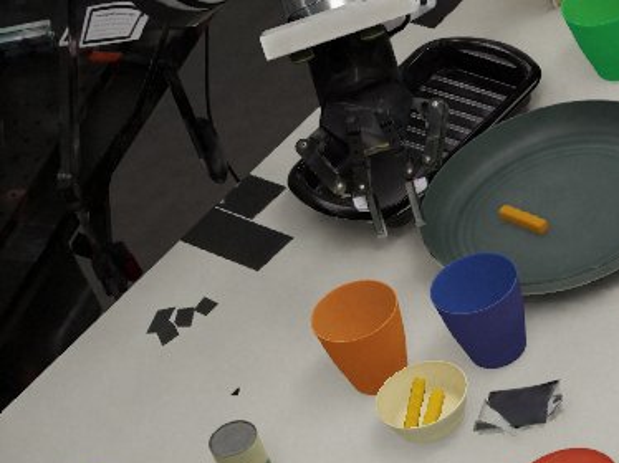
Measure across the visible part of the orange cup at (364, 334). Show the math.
True span ≈ 7.2 cm
Endpoints: (331, 357), (400, 311)
Span in pixels = √((400 - 331)² + (357 - 311)²) = 83 px
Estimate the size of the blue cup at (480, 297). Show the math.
True span ≈ 10.0 cm
Endpoints: (460, 257), (512, 361)
Span in pixels = √((512 - 460)² + (361 - 257)²) = 116 px
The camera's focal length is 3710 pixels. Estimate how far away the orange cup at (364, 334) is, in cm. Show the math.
Depth = focal length · true span / span in pixels = 3710 · 7.2 / 83 = 321.8 cm
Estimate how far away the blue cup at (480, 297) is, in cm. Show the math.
Depth = focal length · true span / span in pixels = 3710 · 10.0 / 116 = 319.8 cm
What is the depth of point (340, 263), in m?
3.367
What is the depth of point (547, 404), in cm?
314.0
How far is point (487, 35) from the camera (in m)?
3.561
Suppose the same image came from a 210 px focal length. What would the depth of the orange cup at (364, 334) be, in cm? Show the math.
Depth = focal length · true span / span in pixels = 210 · 7.2 / 83 = 18.2 cm
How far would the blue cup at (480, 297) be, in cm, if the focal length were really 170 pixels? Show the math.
Depth = focal length · true span / span in pixels = 170 · 10.0 / 116 = 14.7 cm
